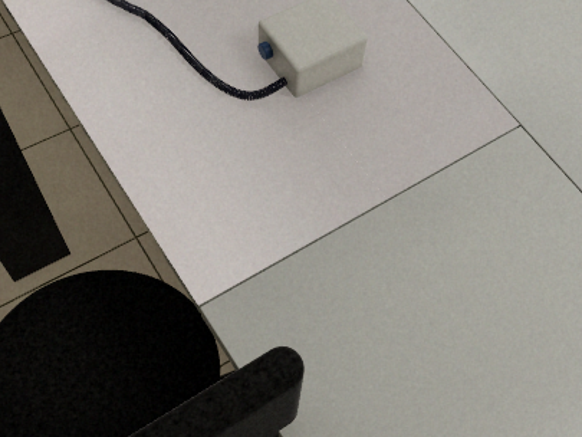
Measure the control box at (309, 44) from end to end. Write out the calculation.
Actual size ~ 15.6 cm
Edge pixels: (268, 64), (354, 23)
Apparent size = sqrt((354 - 268)**2 + (64 - 23)**2) = 95 px
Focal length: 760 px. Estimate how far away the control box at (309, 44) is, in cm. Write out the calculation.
Distance = focal length * actual size / apparent size = 760 * 15.6 / 95 = 124.8 cm
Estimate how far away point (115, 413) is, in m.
1.225
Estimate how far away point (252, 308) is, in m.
1.065
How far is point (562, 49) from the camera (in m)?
1.383
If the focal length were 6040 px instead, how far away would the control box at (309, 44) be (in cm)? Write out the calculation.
Distance = focal length * actual size / apparent size = 6040 * 15.6 / 95 = 991.8 cm
